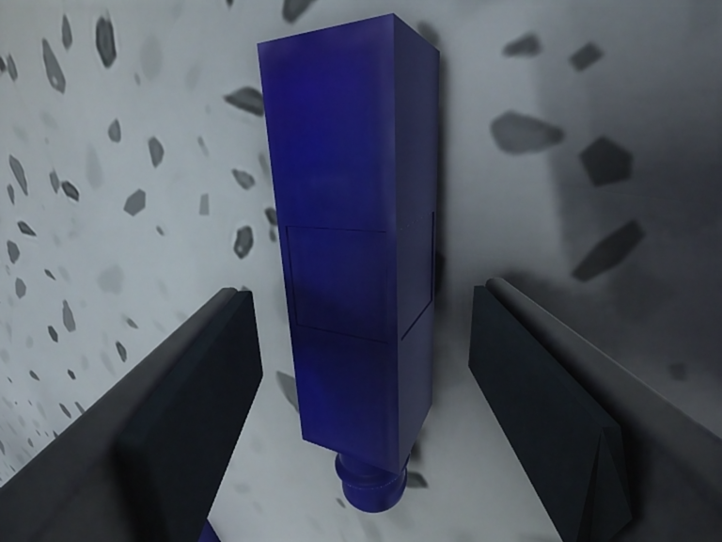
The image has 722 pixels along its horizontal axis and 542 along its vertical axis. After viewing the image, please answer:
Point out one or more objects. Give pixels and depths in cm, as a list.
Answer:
- blue leg (366, 278): 7.9 cm

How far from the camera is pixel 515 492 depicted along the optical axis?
11.2cm

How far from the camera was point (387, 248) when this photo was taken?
0.243 feet

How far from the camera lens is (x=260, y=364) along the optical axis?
0.082 meters

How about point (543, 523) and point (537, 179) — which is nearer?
point (537, 179)

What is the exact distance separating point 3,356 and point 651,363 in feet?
1.339

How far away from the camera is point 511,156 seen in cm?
8.6

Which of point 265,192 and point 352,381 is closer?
point 352,381

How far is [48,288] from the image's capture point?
0.215 m

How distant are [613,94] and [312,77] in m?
0.061

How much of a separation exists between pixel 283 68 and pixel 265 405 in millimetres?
131

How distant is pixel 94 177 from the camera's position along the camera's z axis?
162mm

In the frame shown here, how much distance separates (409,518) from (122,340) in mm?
167

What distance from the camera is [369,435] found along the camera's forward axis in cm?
9.2

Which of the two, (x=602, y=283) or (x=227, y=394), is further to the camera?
(x=602, y=283)

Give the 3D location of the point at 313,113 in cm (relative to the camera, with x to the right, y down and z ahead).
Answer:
(-1.0, -3.2, 7.3)

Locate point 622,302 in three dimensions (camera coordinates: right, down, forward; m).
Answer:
(0.061, 0.007, 0.084)

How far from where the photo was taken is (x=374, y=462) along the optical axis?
94 millimetres
